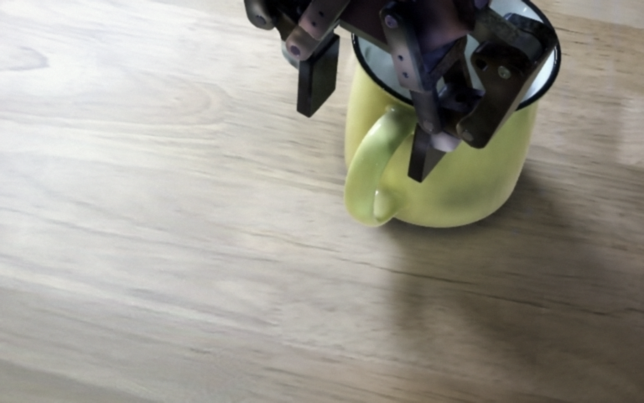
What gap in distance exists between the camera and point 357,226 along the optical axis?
2.927 feet

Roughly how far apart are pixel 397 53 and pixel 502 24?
44 millimetres

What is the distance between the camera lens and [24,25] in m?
0.959

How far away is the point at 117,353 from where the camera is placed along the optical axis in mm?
829

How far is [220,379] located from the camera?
825 mm

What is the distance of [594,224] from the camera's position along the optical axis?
0.908 m

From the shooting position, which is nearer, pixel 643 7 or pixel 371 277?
pixel 371 277

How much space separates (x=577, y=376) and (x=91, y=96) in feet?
0.907

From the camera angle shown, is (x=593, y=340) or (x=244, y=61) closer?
(x=593, y=340)

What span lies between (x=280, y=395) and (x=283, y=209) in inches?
4.24

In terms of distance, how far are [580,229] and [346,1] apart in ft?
0.733

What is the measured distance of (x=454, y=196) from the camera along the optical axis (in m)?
0.871

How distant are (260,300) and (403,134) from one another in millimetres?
101

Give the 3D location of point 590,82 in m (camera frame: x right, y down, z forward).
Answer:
(0.139, -0.061, 0.974)

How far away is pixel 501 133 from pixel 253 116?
143 millimetres

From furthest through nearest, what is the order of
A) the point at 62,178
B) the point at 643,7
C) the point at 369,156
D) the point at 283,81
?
the point at 643,7 → the point at 283,81 → the point at 62,178 → the point at 369,156

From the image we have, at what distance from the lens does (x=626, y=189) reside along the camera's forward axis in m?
0.926

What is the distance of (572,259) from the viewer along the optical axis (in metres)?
0.892

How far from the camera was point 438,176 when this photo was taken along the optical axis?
0.860m

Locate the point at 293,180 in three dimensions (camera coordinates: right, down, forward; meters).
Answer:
(-0.014, -0.010, 0.907)

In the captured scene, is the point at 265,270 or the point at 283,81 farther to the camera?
the point at 283,81

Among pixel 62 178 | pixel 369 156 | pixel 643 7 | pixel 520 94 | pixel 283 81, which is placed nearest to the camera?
pixel 520 94

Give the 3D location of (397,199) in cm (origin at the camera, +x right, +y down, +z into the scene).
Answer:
(3.5, -0.1, 87.6)
